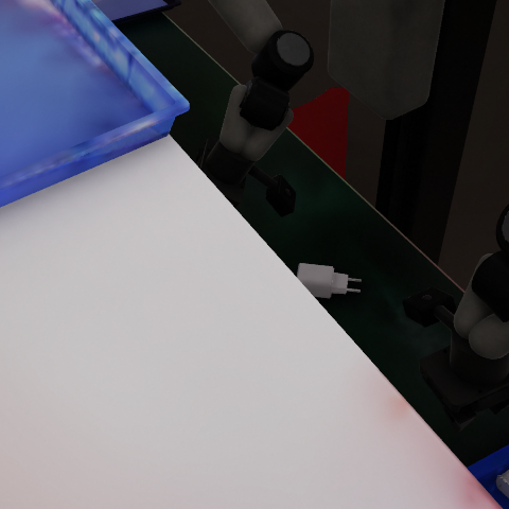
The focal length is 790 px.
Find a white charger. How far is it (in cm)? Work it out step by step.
Position in the image: (329, 282)
Opposite edges: (326, 297), (330, 266)
Size in pixels = √((330 - 326)² + (297 - 266)²) = 31 px
True size ≈ 4.4 cm
Distance from the camera = focal length · true size / size in pixels = 790 · 4.4 / 31 = 112.1 cm
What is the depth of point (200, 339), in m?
0.544
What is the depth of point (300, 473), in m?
0.471
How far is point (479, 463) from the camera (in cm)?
89.6
